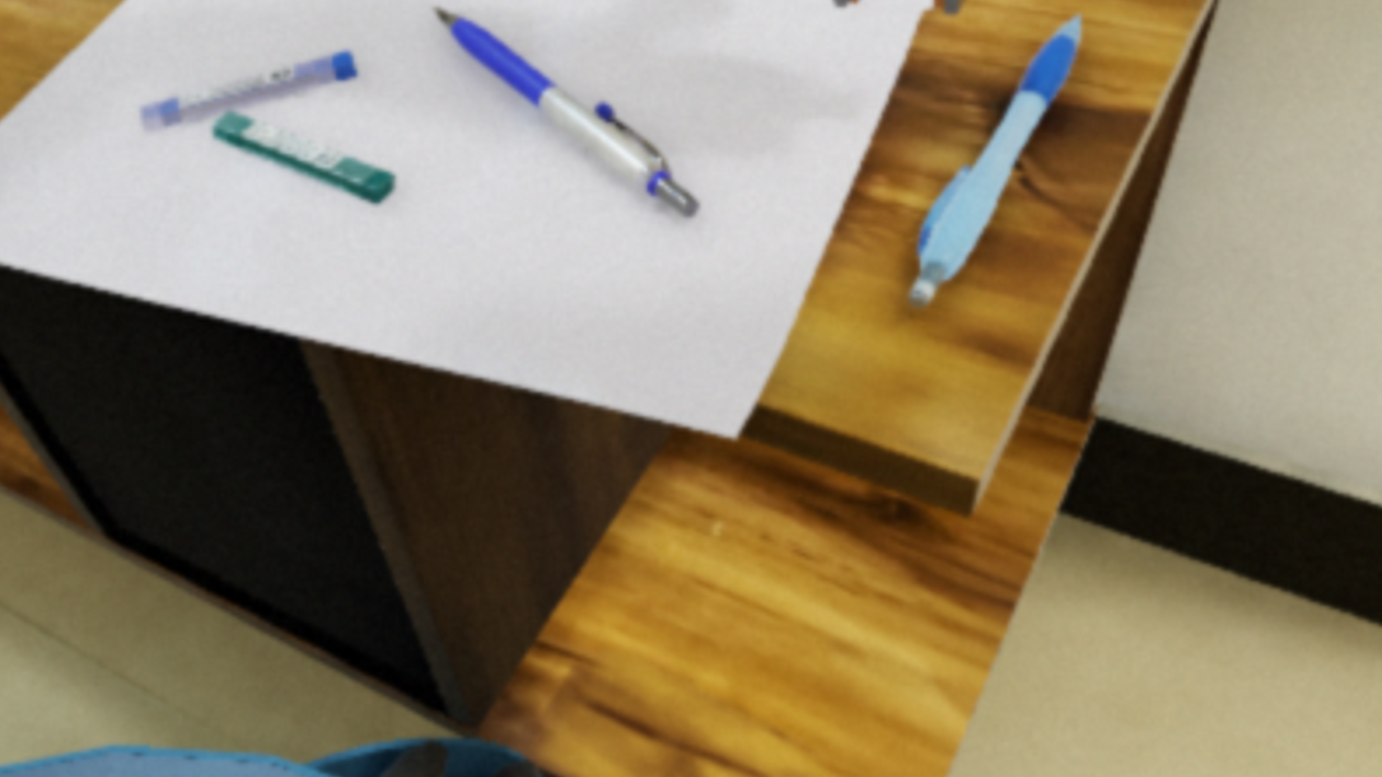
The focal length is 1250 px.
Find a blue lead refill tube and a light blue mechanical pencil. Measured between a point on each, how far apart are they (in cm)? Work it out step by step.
Blue lead refill tube: at (229, 92), depth ≈ 43.1 cm
Light blue mechanical pencil: at (967, 194), depth ≈ 34.0 cm
Difference in the image plane ≈ 22.8 cm
Depth difference = 43.1 - 34.0 = 9.1 cm
Distance = √(difference in the image plane² + depth difference²) = √(22.8² + 9.1²) = 24.5 cm
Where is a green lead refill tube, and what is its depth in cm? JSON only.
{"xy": [264, 141], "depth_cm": 40.9}
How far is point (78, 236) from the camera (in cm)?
39.9
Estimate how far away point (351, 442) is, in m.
0.471
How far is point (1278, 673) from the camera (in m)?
0.707
